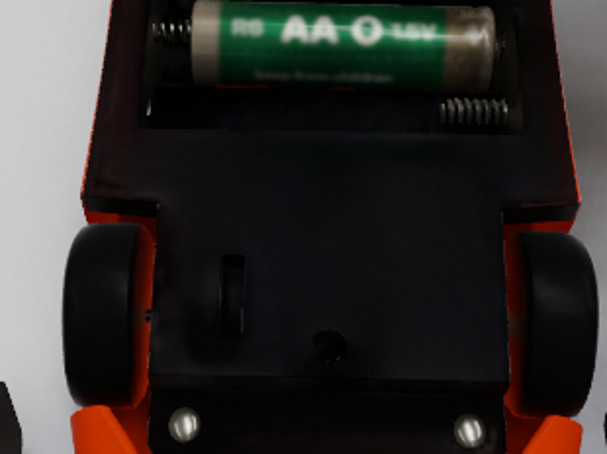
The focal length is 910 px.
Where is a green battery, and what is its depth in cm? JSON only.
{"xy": [466, 36], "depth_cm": 14.4}
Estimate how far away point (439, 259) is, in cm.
12.7
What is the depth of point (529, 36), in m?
0.14
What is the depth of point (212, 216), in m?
0.13
